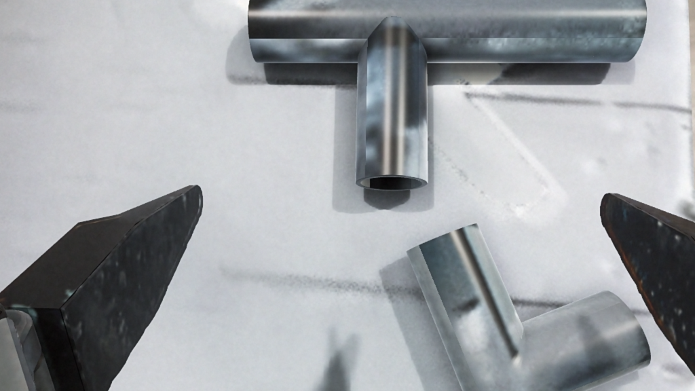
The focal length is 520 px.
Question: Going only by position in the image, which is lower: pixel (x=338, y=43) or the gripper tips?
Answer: The gripper tips.

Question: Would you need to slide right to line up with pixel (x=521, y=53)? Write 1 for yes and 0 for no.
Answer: 1

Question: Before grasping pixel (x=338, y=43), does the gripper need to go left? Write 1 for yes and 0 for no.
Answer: 1

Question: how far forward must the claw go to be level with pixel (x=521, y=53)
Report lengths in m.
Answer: 0.113 m.

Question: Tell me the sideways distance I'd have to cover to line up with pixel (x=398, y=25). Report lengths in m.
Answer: Right: 0.003 m.

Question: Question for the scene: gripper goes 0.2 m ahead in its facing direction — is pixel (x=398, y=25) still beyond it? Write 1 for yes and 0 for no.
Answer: 0

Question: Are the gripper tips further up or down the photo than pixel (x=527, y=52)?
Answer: Down.

